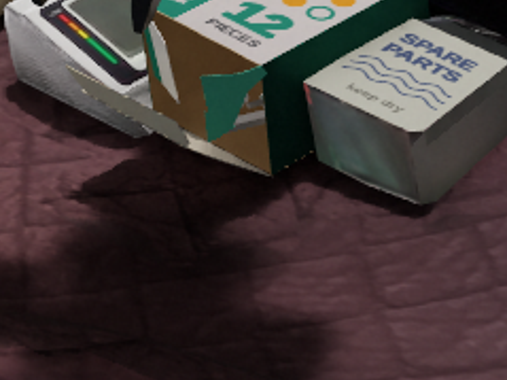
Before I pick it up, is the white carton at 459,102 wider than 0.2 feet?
yep
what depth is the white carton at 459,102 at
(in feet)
about 4.4 feet
